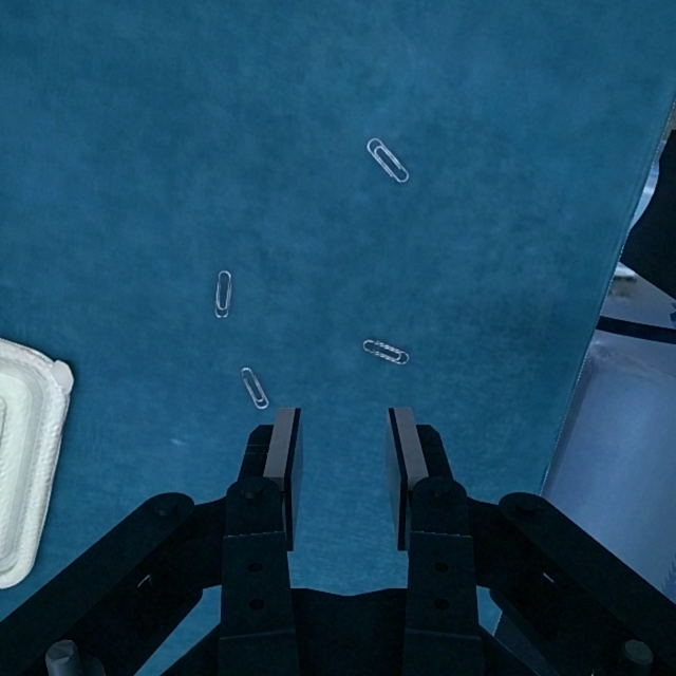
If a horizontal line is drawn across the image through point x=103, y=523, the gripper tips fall above it.
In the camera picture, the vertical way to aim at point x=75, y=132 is up.
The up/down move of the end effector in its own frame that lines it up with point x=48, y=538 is 191 mm down.
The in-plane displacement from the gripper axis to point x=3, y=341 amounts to 197 mm left and 50 mm down.
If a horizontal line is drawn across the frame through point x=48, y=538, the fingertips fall above it.
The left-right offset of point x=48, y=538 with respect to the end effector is 194 mm left.
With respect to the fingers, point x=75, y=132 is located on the left.
